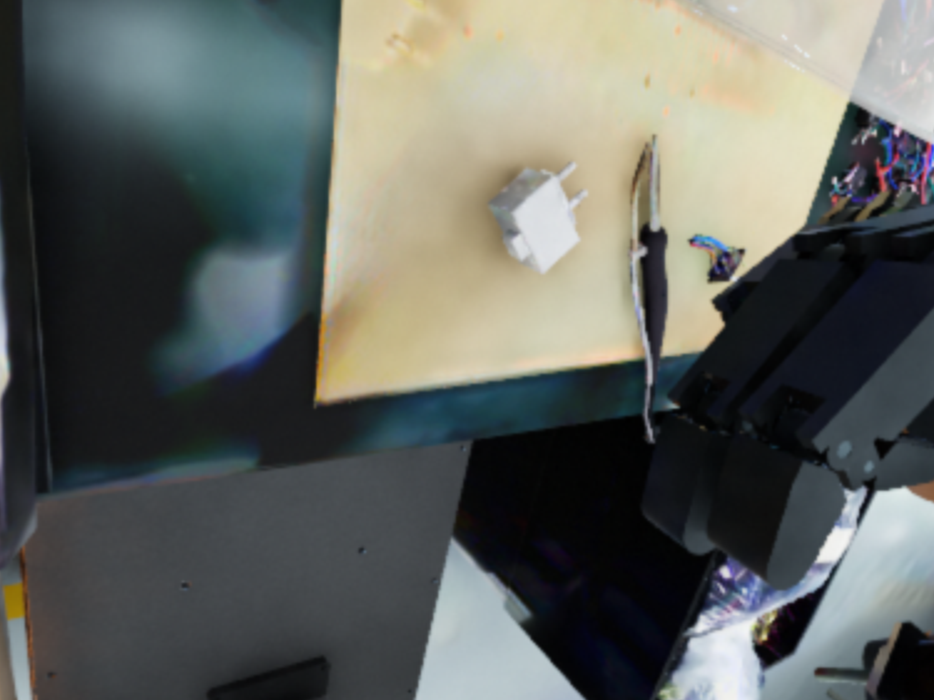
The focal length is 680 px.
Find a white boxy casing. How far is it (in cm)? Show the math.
Pixel: (519, 215)
Opposite edges: (515, 178), (573, 244)
Apparent span = √((573 − 515)² + (244 − 178)²) = 88 px
Actual span ≈ 4.8 cm
Depth = focal length × actual span / apparent span = 680 × 4.8 / 88 = 37.1 cm
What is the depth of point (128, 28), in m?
0.26
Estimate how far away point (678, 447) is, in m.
0.18
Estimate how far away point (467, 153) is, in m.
0.36
